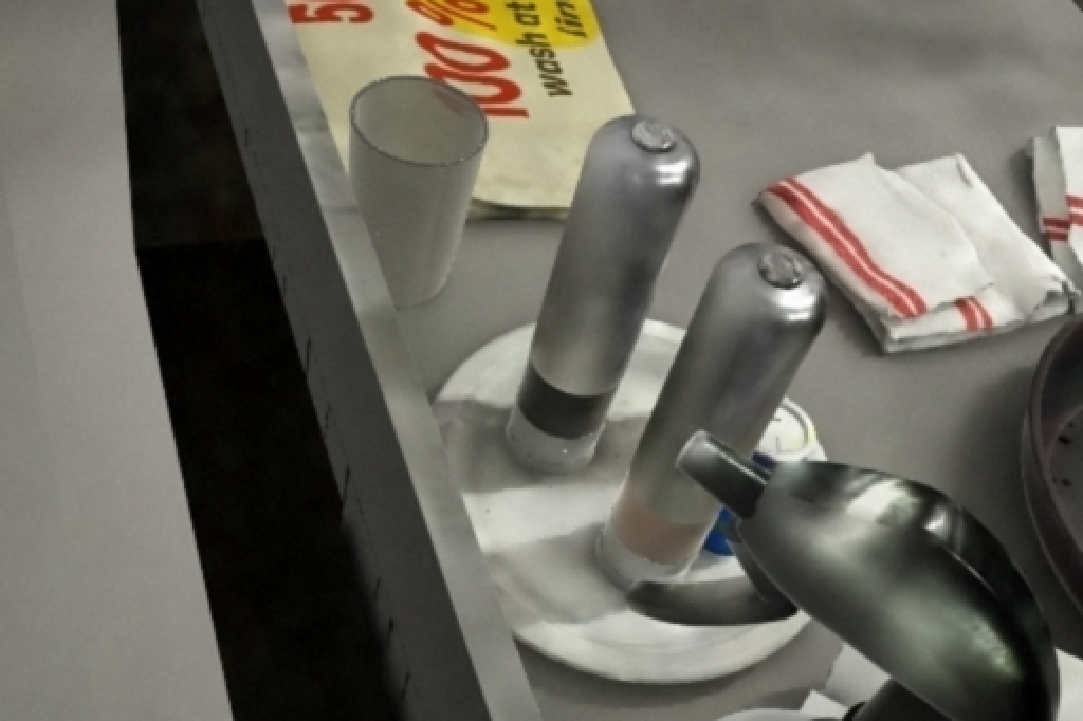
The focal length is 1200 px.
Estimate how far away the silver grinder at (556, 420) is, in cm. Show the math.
Physical size: about 4.7 cm
Edges: (514, 407), (599, 435)
Size in pixels = sqrt((599 - 514)^2 + (435 - 407)^2) = 89 px
Depth = focal length * physical size / size in pixels = 1200 * 4.7 / 89 = 63.4 cm
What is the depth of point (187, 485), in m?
1.60
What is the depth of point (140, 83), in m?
1.61
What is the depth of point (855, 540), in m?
0.29
